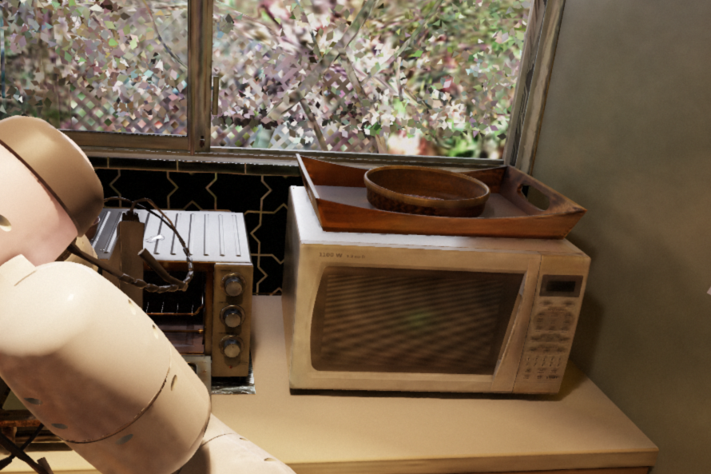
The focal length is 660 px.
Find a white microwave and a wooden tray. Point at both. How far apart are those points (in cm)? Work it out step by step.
White microwave: at (486, 300), depth ~ 117.0 cm
Wooden tray: at (510, 208), depth ~ 140.1 cm
Offset across the image ~ 21.7 cm
Depth offset = 140.1 - 117.0 = 23.1 cm
Straight-line distance = sqrt(offset across the image**2 + depth offset**2) = sqrt(21.7**2 + 23.1**2) = 31.7 cm
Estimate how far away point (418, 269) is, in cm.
114.0
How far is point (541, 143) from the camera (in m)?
1.59
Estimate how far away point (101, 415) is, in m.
0.46
